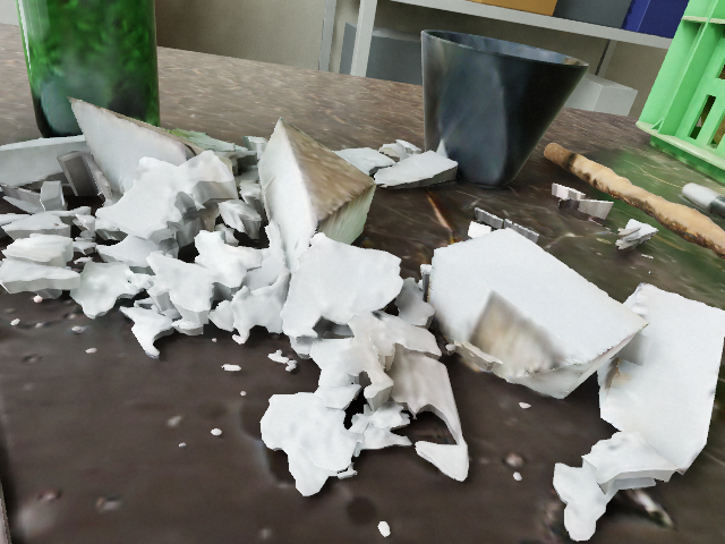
Q1. camera distance: the white block seen at (517,277) less than the dark grey pot seen at (501,125)? Return a boolean.
A1. True

Q2. Tell me how far into the scene the brown stick seen at (687,226) sits, measured from the camera.
A2. 23.7 centimetres.

Q3. nearer the camera? pixel (121,210) or pixel (301,460)
A3. Pixel (301,460).

